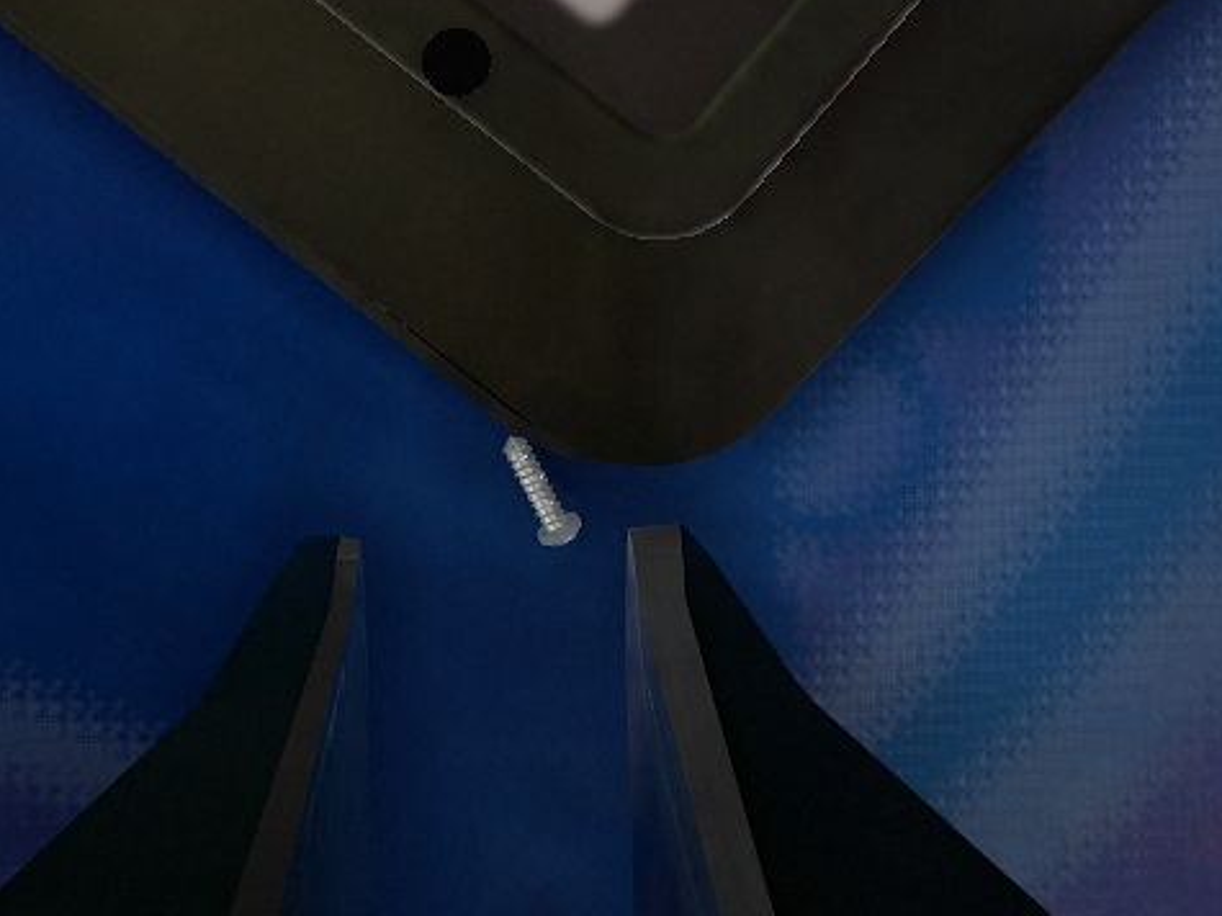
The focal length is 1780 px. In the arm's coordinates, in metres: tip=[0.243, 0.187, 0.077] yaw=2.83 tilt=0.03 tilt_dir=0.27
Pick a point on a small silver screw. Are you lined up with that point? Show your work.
Small silver screw: at (556, 521)
Going straight down, the gripper lands at: (507, 588)
Error right in the picture ~ 0.005 m
Error up in the picture ~ 0.008 m
Picture right, in the arm's axes = (cos(yaw), sin(yaw)) = (cos(2.83), sin(2.83)) = (-0.952, 0.307)
Picture up, in the arm's axes = (-sin(yaw), cos(yaw)) = (-0.307, -0.952)
Move = error right * picture right + error up * picture up = 0.005 * (-0.952, 0.307) + 0.008 * (-0.307, -0.952) = (-0.007, -0.006) m
Goal = tip + move = (0.243, 0.187) + (-0.007, -0.006) = (0.236, 0.181) m
Distance to move = sqrt((-0.007)**2 + (-0.006)**2) = 0.009 m
Lined up (within 0.02 m)? 0.009 < 0.02, so yes
